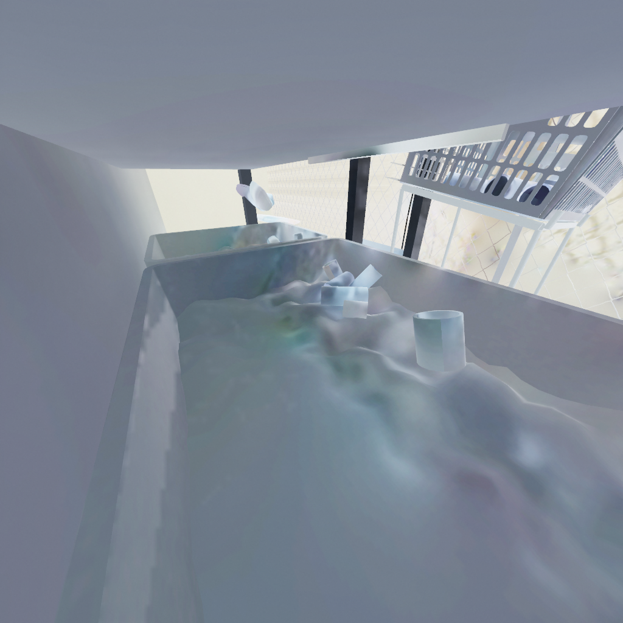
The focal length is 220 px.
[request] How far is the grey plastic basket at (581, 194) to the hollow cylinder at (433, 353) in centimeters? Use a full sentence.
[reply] distance from the grey plastic basket at (581, 194) to the hollow cylinder at (433, 353) is roughly 39.5 centimetres
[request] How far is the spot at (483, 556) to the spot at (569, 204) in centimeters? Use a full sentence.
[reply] distance from the spot at (483, 556) to the spot at (569, 204) is roughly 48.8 centimetres
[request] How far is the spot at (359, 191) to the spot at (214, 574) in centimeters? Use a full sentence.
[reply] distance from the spot at (359, 191) to the spot at (214, 574) is roughly 75.9 centimetres
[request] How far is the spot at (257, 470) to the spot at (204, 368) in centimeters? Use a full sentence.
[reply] distance from the spot at (257, 470) to the spot at (204, 368) is roughly 14.0 centimetres
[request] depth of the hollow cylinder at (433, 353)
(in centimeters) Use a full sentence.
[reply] The z-distance from the camera to the hollow cylinder at (433, 353) is 25.5 centimetres.
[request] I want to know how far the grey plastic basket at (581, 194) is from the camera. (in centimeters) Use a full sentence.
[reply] Looking through the camera, the grey plastic basket at (581, 194) is about 35.7 centimetres away.
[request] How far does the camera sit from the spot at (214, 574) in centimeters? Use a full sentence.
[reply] From the viewpoint of this photo, the spot at (214, 574) is 13.7 centimetres away.
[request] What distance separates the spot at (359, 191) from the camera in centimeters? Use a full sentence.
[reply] Looking through the camera, the spot at (359, 191) is about 65.0 centimetres away.
